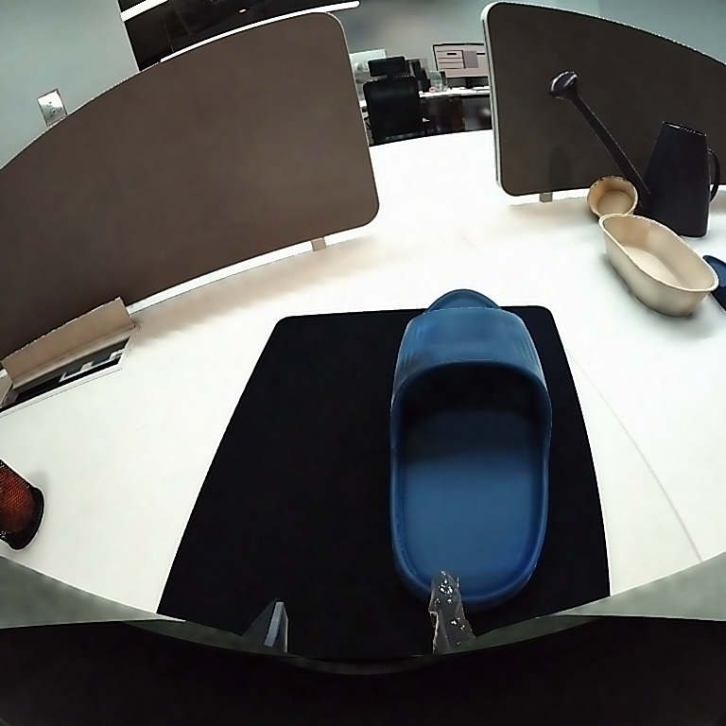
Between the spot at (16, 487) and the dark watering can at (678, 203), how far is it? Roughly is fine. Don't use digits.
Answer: Ninety-five centimetres
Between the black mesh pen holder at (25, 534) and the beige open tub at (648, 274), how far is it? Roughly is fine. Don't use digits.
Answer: Seventy centimetres
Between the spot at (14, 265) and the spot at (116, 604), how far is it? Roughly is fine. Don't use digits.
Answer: Seventy-one centimetres
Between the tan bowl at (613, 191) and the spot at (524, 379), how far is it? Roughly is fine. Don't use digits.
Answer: Forty-five centimetres
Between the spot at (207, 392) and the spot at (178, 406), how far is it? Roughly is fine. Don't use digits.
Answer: Four centimetres
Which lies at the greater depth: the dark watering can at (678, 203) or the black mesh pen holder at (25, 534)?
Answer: The dark watering can
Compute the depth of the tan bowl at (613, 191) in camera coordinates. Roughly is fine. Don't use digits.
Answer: Forty-four centimetres
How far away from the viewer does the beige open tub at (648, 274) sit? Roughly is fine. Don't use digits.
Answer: Twenty-seven centimetres
